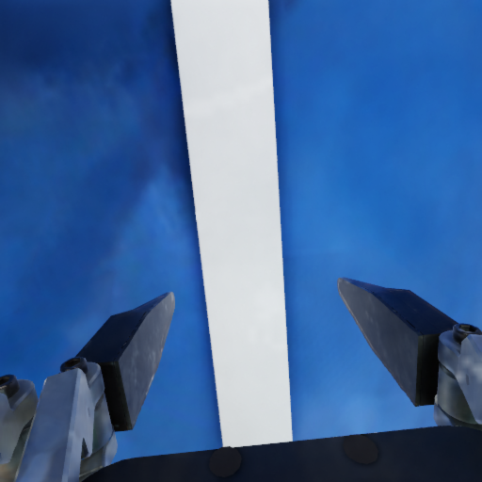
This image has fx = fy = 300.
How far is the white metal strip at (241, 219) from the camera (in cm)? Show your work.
Physical size ≈ 4.6 cm
Edge pixels: (196, 224), (280, 215)
Apparent size = √((280 − 196)² + (224 − 215)²) = 84 px
Depth = focal length × physical size / apparent size = 300 × 4.6 / 84 = 16.4 cm
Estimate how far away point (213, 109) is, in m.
0.151
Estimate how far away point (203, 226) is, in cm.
16.4
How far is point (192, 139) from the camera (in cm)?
15.4
